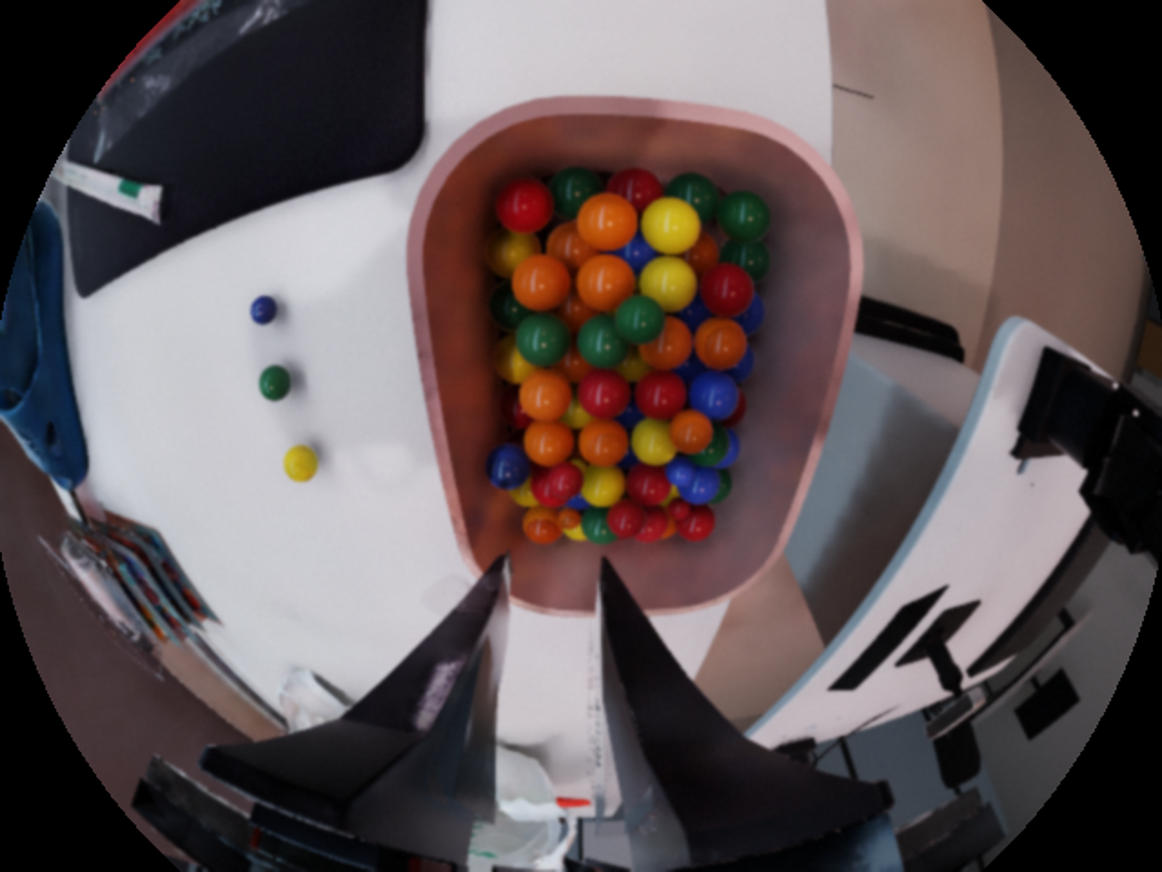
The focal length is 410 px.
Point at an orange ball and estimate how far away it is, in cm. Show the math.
Position in the image: (558, 435)
Edge pixels: (525, 442), (573, 442)
Apparent span = 573 − 525 = 48 px
Physical span ≈ 1.6 cm
Distance = focal length × physical span ÷ apparent span = 410 × 1.6 ÷ 48 = 13.7 cm
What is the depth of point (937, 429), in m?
0.352
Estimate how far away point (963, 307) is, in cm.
82.4
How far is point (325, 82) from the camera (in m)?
0.089
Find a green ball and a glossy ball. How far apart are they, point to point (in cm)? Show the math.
Green ball: at (543, 329), depth ≈ 11.6 cm
Glossy ball: at (596, 384), depth ≈ 12.6 cm
Offset across the image ≈ 2.2 cm
Depth offset = 12.6 − 11.6 = 1.0 cm
Total distance = √(offset across the image² + depth offset²) = √(2.2² + 1.0²) = 2.4 cm
